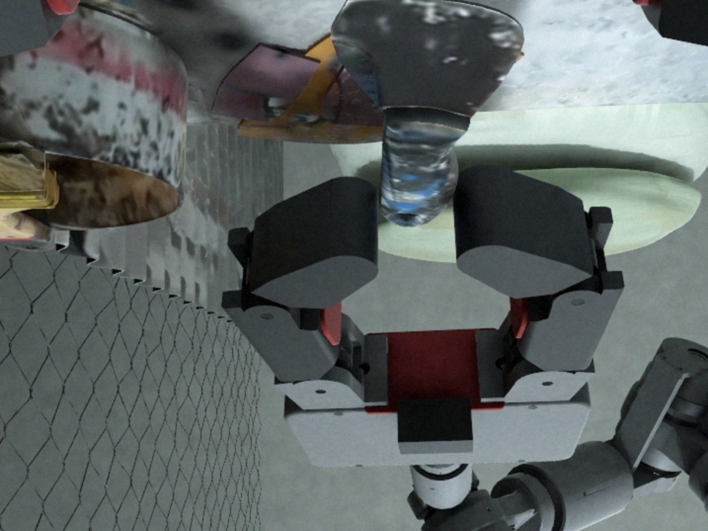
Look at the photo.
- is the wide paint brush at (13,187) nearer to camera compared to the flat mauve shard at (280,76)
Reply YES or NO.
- YES
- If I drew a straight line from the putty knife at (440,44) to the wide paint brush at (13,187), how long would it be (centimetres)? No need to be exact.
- 24 centimetres
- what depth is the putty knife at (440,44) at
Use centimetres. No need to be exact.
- 22 centimetres
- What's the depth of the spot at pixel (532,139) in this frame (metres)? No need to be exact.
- 1.38 metres
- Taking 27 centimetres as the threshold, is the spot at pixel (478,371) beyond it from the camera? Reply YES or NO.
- YES
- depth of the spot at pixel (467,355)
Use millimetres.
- 470 millimetres
